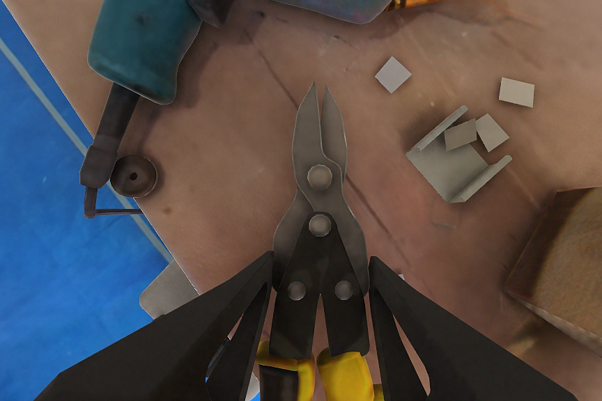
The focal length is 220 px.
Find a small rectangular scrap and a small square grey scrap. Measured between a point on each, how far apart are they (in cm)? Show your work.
Small rectangular scrap: at (524, 97), depth: about 16.7 cm
Small square grey scrap: at (391, 76), depth: about 16.4 cm
Gap in the image plane: about 10.3 cm
Depth gap = 16.7 - 16.4 = 0.3 cm
Total distance = sqrt(gap in the image plane^2 + depth gap^2) = sqrt(10.3^2 + 0.3^2) = 10.3 cm
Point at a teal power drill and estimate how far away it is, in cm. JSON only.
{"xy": [129, 44], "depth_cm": 12.9}
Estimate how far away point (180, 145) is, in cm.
16.1
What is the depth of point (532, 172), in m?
0.168
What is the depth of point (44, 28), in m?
0.163
